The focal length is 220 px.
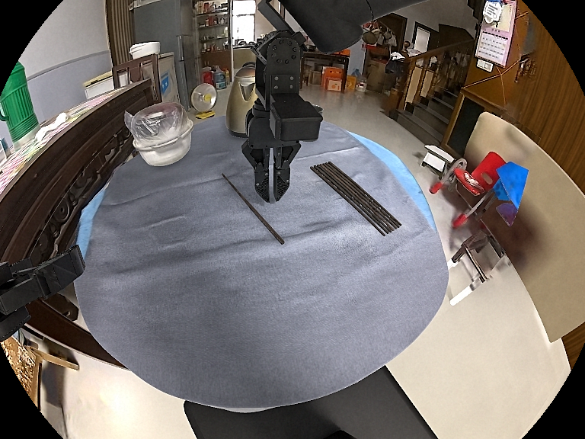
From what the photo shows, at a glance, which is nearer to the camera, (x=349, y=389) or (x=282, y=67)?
(x=282, y=67)

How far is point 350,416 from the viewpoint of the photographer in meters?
0.387

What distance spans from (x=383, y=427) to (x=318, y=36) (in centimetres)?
82.6

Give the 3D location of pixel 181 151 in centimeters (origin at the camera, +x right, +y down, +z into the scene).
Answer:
(-29.5, -18.1, 51.2)

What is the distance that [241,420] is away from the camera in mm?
372

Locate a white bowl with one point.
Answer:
(175,148)

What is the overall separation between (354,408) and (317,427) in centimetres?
10.8

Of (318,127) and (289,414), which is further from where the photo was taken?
(289,414)

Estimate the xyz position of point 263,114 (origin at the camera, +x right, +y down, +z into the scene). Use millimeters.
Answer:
(-38, -141, 270)

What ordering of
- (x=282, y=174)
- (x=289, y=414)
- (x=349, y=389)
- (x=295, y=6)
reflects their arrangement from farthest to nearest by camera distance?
(x=349, y=389), (x=289, y=414), (x=282, y=174), (x=295, y=6)

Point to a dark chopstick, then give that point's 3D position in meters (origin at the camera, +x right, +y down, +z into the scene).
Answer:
[247,203], at (-0.087, -0.031, 0.421)

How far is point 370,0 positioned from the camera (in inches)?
6.18

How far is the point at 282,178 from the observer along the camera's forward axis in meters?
0.372

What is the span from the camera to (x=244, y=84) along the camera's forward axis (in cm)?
49.7

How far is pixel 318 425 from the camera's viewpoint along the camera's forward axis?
14.65 inches

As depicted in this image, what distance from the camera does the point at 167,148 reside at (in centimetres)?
46.7

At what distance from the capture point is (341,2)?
6.49 inches

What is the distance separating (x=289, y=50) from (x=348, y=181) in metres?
0.342

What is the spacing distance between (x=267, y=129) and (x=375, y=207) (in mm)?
275

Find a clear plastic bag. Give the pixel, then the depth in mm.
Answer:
[146,124], 411 mm
